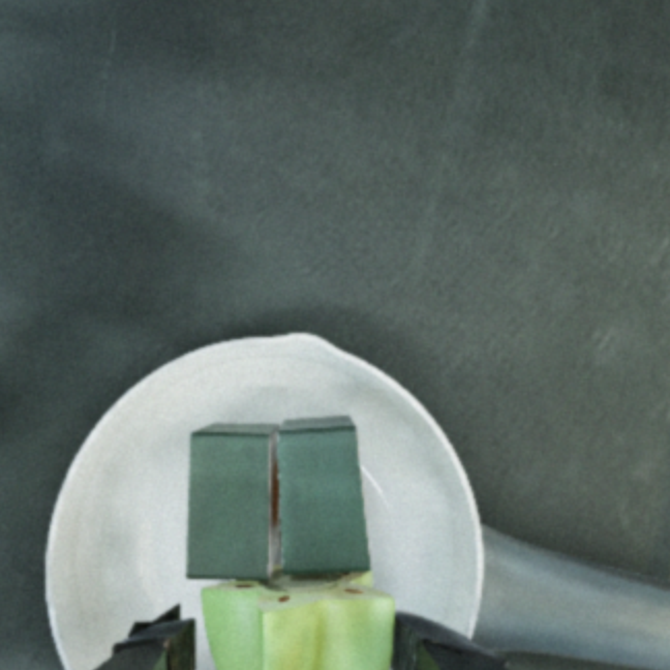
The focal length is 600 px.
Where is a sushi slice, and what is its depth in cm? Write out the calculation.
Location: (236, 511)
Endpoints: (232, 423), (232, 580)
Span in the image = 580 - 423 = 157 px
Real span: about 4.0 cm
Depth = focal length * real span / span in the image = 600 * 4.0 / 157 = 15.3 cm
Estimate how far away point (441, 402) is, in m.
0.198
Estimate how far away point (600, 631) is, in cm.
15.8
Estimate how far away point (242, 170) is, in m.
0.209
